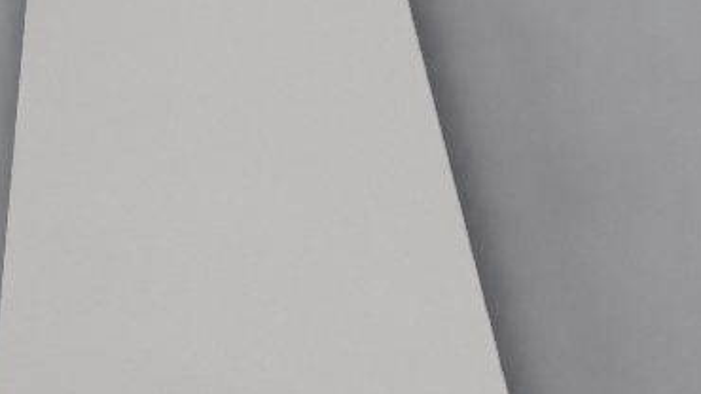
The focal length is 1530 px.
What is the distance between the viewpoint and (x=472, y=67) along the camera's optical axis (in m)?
0.10

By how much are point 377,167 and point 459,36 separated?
1.0cm

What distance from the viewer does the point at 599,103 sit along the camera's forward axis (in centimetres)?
10.3

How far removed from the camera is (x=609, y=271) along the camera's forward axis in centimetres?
10.6

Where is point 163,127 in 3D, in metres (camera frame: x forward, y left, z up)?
(0.099, 0.012, 0.004)

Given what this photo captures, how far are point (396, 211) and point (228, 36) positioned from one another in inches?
0.62

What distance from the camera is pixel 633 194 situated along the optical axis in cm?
10.5

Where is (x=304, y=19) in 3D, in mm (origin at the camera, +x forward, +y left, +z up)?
(97, 3, 11)

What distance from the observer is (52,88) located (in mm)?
99

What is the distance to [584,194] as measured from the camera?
0.10m

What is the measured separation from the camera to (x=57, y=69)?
0.10 metres

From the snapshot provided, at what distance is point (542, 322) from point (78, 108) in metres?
0.04

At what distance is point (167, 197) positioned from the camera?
0.10 m

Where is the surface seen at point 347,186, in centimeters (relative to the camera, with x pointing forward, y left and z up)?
(10.0, 0.0, 0.1)

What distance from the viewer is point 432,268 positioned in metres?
0.10
